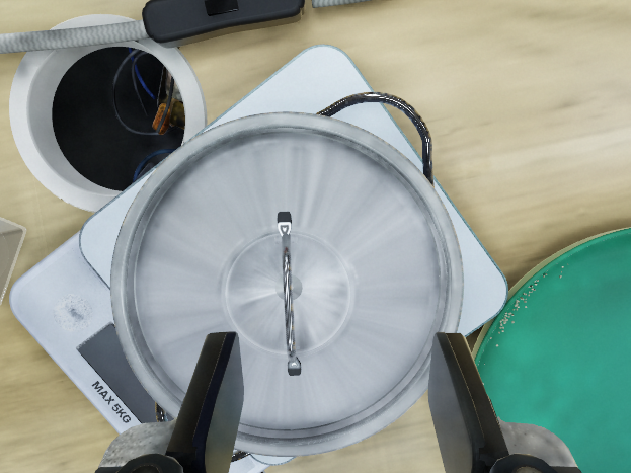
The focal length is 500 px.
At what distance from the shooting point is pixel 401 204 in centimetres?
17.2

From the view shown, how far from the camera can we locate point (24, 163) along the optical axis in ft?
0.824

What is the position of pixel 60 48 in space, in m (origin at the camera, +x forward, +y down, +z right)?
(0.233, -0.086, -0.116)

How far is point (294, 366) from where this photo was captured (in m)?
0.173

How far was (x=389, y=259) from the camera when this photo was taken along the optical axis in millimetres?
172

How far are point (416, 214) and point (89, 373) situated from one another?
0.590ft

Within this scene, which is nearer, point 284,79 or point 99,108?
point 284,79

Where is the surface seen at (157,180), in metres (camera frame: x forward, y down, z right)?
(0.166, -0.018, -0.052)

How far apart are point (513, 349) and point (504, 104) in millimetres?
126

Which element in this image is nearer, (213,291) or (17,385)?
(213,291)

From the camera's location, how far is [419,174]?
6.51 inches

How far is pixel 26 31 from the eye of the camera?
0.794 feet

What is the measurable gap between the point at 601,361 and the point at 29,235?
0.301 m

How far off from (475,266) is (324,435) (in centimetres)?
10.4

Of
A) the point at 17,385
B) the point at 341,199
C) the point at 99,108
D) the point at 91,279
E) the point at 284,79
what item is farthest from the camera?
the point at 99,108

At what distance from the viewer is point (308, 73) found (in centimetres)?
21.8

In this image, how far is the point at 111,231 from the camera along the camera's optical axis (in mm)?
230

